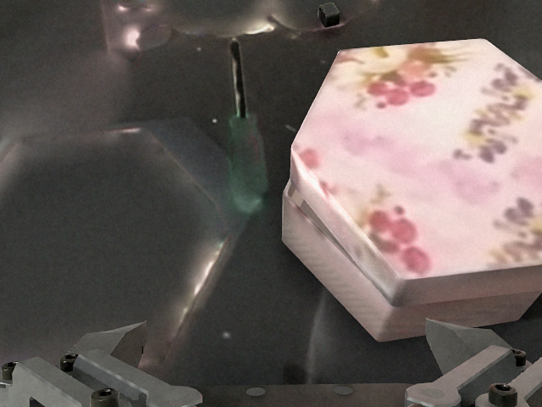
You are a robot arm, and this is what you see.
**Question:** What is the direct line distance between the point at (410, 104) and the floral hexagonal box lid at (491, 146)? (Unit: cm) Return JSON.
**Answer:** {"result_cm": 4.4}

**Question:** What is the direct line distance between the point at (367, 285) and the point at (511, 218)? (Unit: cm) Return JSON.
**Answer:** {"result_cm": 6.9}

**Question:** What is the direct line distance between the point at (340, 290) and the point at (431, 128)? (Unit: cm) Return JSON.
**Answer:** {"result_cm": 9.2}

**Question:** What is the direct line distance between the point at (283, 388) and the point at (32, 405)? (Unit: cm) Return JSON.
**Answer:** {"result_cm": 5.6}

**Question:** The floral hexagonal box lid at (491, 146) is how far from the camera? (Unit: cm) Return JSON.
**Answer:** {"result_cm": 27.8}

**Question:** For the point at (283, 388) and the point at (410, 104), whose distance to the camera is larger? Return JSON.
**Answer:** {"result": "point at (410, 104)"}

